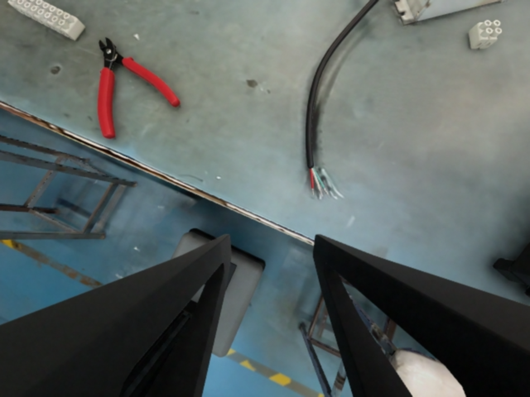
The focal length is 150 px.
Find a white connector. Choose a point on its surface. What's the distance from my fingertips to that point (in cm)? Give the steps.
Where the fingertips would meet: at (272, 245), depth ≈ 8.3 cm
White connector: at (481, 35), depth ≈ 18.8 cm
Ahead = object depth − fingertip depth = 18.8 − 8.3 = 10.5 cm
Right of the fingertips ≈ 25.9 cm
Down from the fingertips ≈ -22.4 cm
Distance = √(ahead² + right² + down²) = √(10.5² + 25.9² + (-22.4)²) = 35.8 cm
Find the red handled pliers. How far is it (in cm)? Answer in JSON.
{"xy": [103, 112], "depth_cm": 18.3}
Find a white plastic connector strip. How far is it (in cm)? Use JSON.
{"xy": [40, 8], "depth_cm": 19.9}
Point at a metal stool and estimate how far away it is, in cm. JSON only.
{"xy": [29, 204], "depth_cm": 88.4}
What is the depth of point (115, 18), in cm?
20.9
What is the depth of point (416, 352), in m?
0.361
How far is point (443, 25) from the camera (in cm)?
20.3
